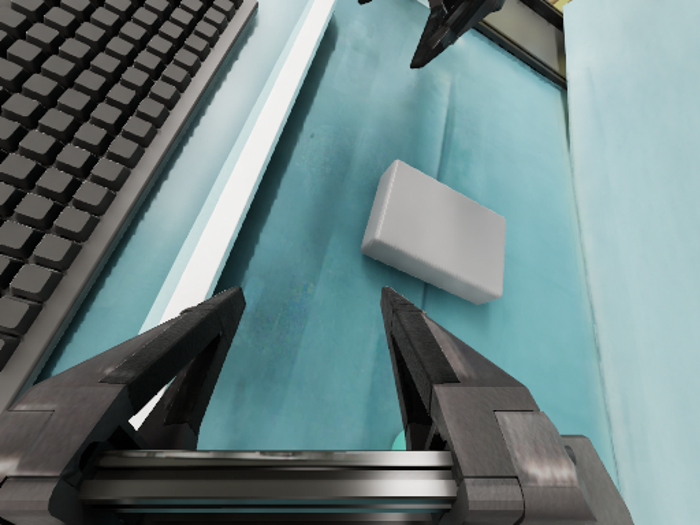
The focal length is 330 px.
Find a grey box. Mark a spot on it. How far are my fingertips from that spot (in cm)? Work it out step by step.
Where the fingertips would meet: pixel (311, 296), depth ≈ 15.1 cm
Grey box: pixel (417, 239), depth ≈ 26.9 cm
Forward = object depth − fingertip depth = 26.9 − 15.1 = 11.8 cm
Right of the fingertips ≈ 7.3 cm
Down from the fingertips ≈ -3.4 cm
Distance = √(forward² + right² + down²) = √(11.8² + 7.3² + (-3.4)²) = 14.3 cm
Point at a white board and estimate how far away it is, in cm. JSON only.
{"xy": [226, 230], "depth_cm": 20.0}
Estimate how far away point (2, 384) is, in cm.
16.1
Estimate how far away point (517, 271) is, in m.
0.351
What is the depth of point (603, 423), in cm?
32.8
